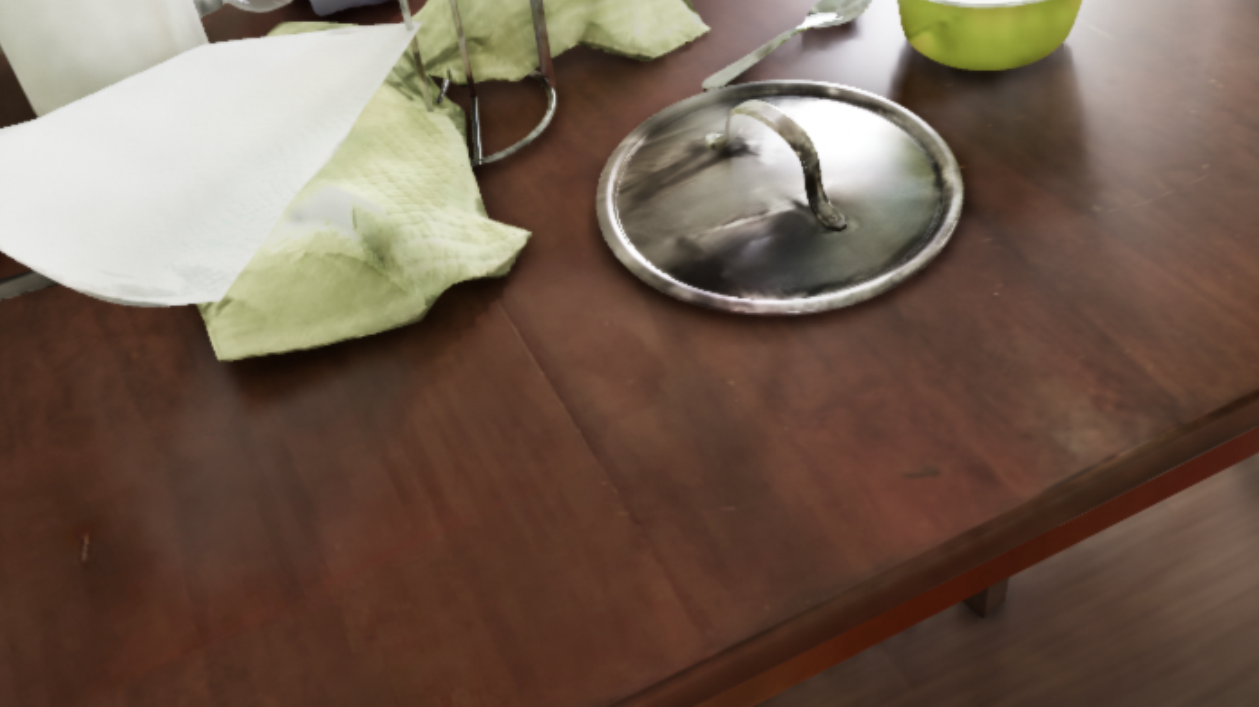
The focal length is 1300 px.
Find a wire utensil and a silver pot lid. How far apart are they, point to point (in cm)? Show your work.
Wire utensil: at (543, 47), depth ≈ 77.1 cm
Silver pot lid: at (746, 192), depth ≈ 68.7 cm
Offset in the image plane ≈ 14.6 cm
Depth offset = 77.1 - 68.7 = 8.4 cm
Total distance = √(offset in the image plane² + depth offset²) = √(14.6² + 8.4²) = 16.8 cm
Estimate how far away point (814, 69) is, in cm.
78.3
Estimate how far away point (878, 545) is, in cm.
53.1
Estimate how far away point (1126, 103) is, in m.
0.725
